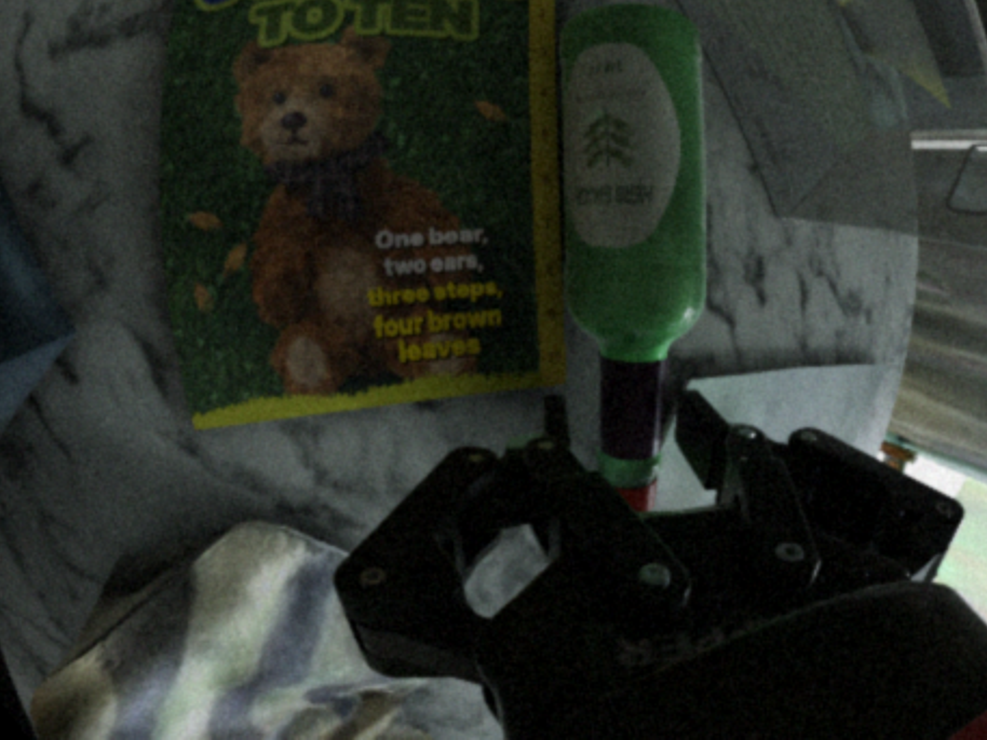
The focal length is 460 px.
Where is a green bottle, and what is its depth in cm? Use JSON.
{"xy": [646, 268], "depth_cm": 12.8}
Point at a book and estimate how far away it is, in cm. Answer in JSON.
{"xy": [344, 184], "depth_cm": 12.5}
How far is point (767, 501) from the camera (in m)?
0.081
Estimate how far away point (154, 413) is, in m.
0.113
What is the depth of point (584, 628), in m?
0.061
